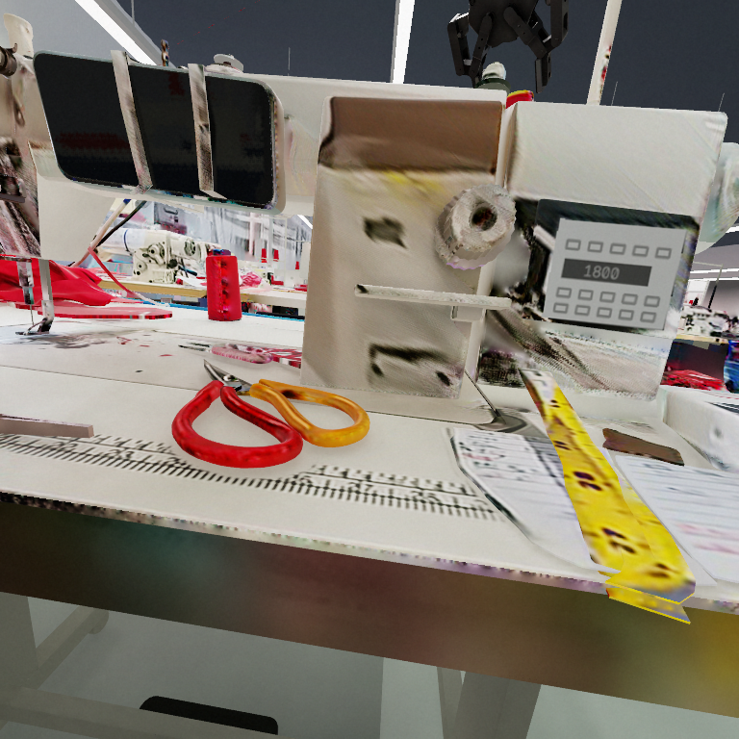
how far away is the paper ticket at (700,498) from the camera in this shot
Use millimeters. Just the number.
155
From this vantage point, how far off is the black strapped phone at (252,107), in millimeters? Just the number.
222
Between the yellow measuring tape at (646,567) and the red-orange scissors at (292,445), what's closest to the camera?
yellow measuring tape
How far is the surface at (143,141) from where the picture was taken, in millimeters? Just the number.
235
Tell me how far into the scene the surface at (621,168) sits, measured from the camera. Use millimeters. Just the number.
219
